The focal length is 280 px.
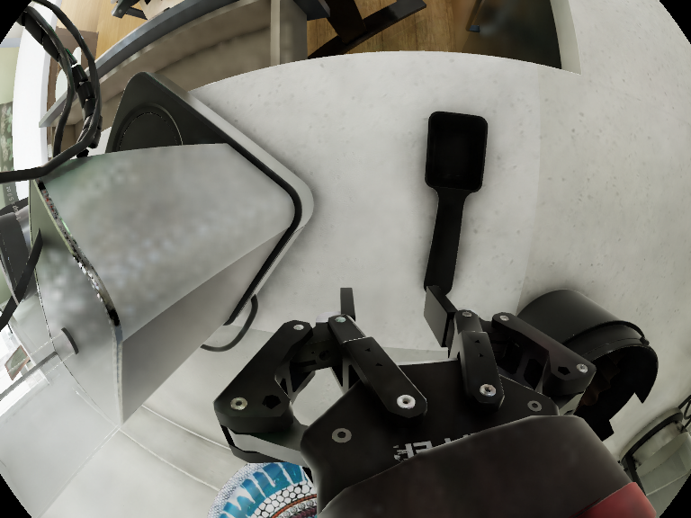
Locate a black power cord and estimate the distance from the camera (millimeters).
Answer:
(216, 350), 305 millimeters

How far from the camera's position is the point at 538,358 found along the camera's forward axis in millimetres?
93

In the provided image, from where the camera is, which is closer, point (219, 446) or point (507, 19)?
point (507, 19)

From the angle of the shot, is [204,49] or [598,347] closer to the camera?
[598,347]

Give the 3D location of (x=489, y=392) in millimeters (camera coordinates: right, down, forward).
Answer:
(42, 39, 68)

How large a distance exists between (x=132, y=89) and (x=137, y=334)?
27.5 centimetres

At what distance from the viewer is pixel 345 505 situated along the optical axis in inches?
1.44

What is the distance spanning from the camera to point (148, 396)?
14.9cm

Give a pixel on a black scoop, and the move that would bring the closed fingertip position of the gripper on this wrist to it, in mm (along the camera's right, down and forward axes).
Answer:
(449, 173), offset (54, -92, 30)

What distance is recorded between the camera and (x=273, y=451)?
6.8 centimetres

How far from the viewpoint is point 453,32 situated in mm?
800

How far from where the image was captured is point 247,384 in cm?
7.9

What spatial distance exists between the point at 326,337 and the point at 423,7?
1173mm

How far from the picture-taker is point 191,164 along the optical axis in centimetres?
14.1

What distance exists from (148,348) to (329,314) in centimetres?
9.0

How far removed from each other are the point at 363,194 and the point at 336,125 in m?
0.06

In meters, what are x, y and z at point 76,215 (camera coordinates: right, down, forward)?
(-0.097, -0.016, 0.067)

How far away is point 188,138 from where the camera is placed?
201mm

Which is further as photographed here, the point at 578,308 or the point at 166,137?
the point at 166,137
